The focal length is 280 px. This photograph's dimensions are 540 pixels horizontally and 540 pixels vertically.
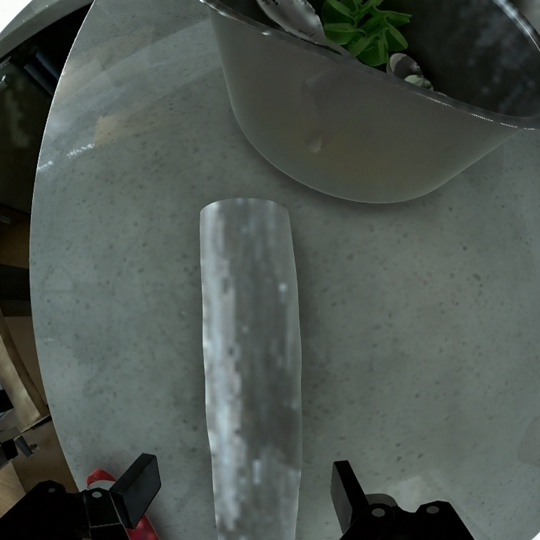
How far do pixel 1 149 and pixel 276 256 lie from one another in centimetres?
93.4

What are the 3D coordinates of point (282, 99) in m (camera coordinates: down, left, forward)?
(-0.058, -0.004, 0.083)

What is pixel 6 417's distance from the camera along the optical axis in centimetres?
30.0

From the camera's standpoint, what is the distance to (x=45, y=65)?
0.329 m

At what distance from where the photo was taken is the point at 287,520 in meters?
0.093

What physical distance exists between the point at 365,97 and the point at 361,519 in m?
0.128

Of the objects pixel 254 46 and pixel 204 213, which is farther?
pixel 204 213

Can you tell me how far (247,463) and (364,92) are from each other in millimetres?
130

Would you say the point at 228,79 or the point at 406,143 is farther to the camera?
the point at 228,79

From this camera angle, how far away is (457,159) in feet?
0.277

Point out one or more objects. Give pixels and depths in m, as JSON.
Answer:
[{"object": "grey tapered tube", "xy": [237, 228], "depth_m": 0.105}]

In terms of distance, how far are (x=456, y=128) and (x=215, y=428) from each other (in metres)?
0.137

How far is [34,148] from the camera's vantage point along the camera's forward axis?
22.02 inches

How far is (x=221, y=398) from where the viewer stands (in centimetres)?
10.0

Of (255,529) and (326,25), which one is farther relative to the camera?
(326,25)

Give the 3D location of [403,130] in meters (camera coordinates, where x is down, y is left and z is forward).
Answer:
(-0.042, -0.041, 0.071)

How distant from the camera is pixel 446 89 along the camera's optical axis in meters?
0.148

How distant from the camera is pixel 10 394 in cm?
30.6
